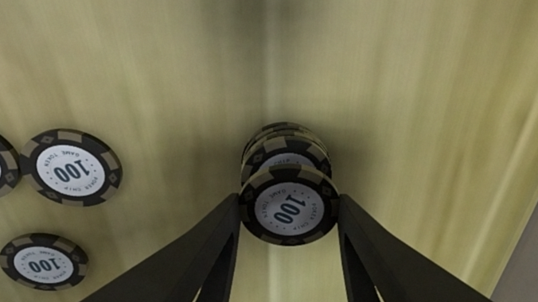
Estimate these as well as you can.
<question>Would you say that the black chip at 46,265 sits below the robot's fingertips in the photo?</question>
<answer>yes</answer>
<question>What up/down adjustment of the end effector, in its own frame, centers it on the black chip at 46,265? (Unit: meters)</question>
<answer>down: 0.051 meters</answer>
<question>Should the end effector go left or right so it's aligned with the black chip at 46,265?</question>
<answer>left</answer>
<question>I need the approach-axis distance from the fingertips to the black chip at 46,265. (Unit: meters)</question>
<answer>0.011 meters</answer>
